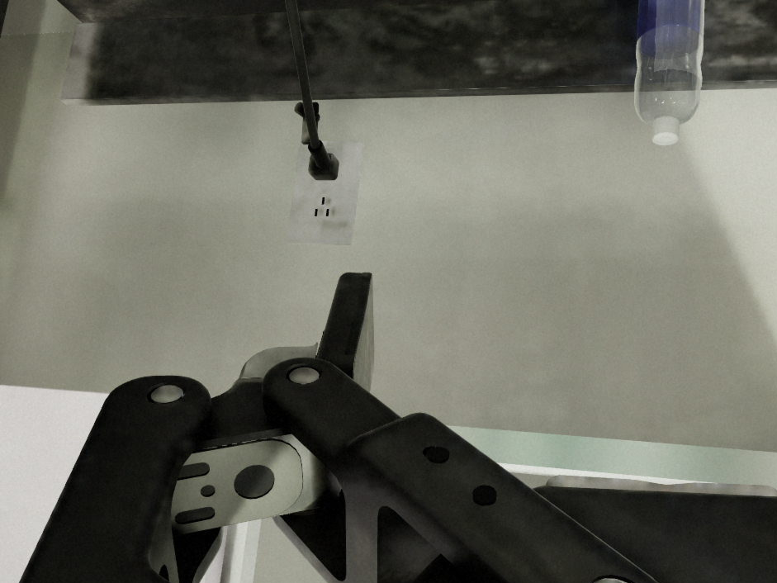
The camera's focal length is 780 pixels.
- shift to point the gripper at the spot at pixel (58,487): Left: 256 millimetres, down: 231 millimetres.
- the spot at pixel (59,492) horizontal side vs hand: Left.
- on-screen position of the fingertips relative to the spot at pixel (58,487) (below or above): Above.
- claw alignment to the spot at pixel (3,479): Left: 294 millimetres, down: 233 millimetres.
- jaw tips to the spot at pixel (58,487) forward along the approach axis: 206 millimetres.
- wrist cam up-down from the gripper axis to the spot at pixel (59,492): Down: 233 millimetres.
